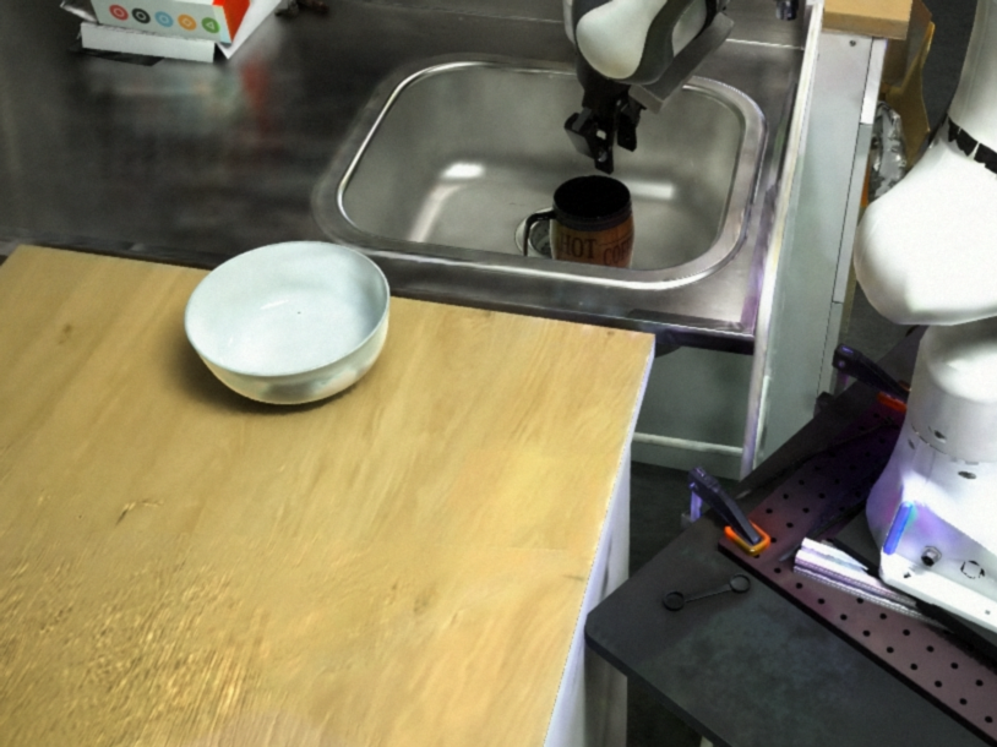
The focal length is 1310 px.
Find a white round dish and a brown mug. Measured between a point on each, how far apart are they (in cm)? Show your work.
White round dish: pixel (274, 307), depth ≈ 123.3 cm
Brown mug: pixel (605, 236), depth ≈ 144.8 cm
Offset across the image ≈ 32.0 cm
Depth offset = 144.8 - 123.3 = 21.5 cm
Straight-line distance = √(offset across the image² + depth offset²) = √(32.0² + 21.5²) = 38.6 cm
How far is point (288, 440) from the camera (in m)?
1.131
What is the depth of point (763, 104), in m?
1.519
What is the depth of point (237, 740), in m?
0.928
